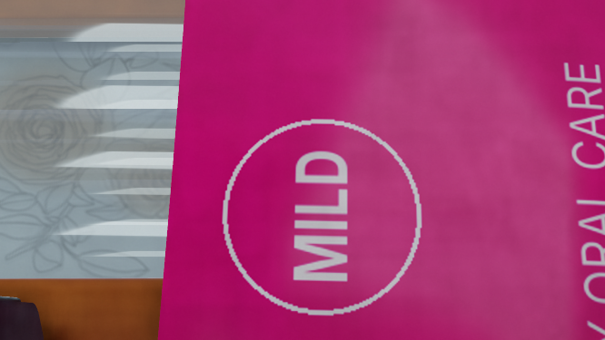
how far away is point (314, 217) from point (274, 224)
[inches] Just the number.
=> 0.1
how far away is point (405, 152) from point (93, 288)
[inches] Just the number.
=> 1.8
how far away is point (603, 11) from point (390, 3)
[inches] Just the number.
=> 0.7
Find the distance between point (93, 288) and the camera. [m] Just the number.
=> 0.097
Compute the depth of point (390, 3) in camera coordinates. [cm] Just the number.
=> 7.0
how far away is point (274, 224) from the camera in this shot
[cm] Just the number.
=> 6.4
